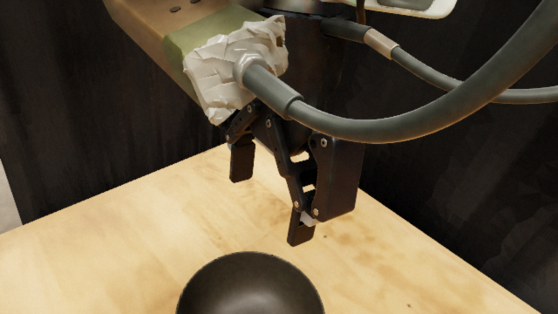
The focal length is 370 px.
- Distance of the surface at (511, 134) from the lens (inches)? A rough figure will do.
- 21 inches
- is the surface at (363, 76) more distant from the lens than the surface at (555, 106)
Write 1 for yes and 0 for no.
- 1
- Nearer to camera: the surface at (501, 131), or the surface at (243, 41)?
- The surface at (243, 41)
- Please tell me the depth of the surface at (148, 156) as seen from the camera. (Unit: inches) A rough figure will do.
- 30 inches
- I want to know how far the surface at (470, 247) is from the camera. (Unit: inches) A rough figure will do.
- 25 inches
- Find the real distance, not the image one, between the surface at (243, 41) and the surface at (511, 134). (Unit: inches) A rough figure will do.
- 21 inches
- So how far is the surface at (470, 247) from the surface at (363, 76) (inches)? A rough figure will do.
- 14 inches
